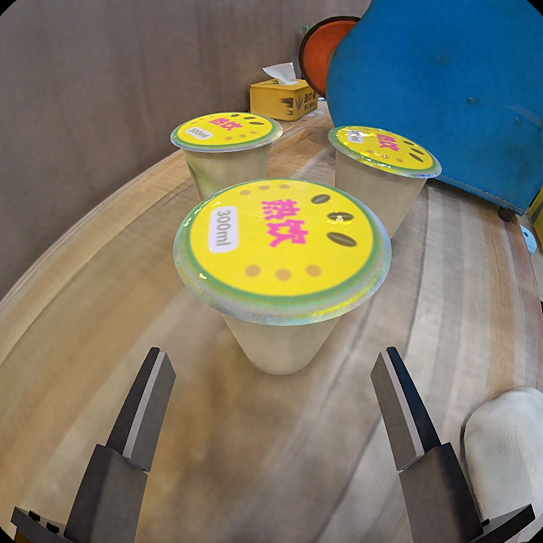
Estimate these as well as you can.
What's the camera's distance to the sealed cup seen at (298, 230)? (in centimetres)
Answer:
10.3cm
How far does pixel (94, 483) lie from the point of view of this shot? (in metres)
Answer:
0.042m
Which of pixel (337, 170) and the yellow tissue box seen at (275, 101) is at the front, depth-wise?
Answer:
pixel (337, 170)
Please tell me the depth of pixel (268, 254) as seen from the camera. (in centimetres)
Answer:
9.4cm
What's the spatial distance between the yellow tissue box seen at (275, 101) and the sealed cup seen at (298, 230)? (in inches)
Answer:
19.0in
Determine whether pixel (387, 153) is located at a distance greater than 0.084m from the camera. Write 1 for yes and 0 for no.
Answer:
1
